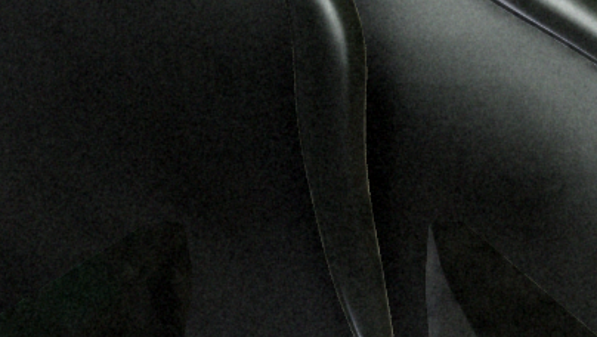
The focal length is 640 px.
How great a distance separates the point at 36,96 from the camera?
0.452ft

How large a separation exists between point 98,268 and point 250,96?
0.072 metres

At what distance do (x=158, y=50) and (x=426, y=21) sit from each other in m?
0.053

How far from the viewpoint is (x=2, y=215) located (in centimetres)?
15.0

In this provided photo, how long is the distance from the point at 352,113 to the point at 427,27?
2.2cm

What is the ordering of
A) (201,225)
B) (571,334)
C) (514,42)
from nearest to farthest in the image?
(571,334)
(514,42)
(201,225)

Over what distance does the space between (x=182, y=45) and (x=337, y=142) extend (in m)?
0.036

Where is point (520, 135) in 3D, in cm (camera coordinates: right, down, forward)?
(4.6, -0.7, 12.9)

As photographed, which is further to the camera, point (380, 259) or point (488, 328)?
point (380, 259)

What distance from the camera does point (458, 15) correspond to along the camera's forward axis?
0.399 feet

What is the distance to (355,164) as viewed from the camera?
0.417 feet

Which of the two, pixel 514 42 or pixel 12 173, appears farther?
pixel 12 173

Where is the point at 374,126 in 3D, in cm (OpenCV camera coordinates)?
(1.6, -0.9, 13.2)

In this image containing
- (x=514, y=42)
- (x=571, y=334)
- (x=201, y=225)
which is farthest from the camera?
(x=201, y=225)

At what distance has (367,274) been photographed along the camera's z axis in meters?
0.136

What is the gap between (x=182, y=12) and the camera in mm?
128

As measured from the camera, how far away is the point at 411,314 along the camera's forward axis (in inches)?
5.84

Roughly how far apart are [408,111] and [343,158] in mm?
17

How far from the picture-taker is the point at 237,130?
0.136 m

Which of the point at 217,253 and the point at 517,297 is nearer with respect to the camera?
the point at 517,297

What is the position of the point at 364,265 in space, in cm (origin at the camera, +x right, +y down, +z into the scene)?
(1.4, 2.1, 13.5)

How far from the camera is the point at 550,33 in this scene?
11.4 centimetres

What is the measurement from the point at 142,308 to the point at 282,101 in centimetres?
7.4
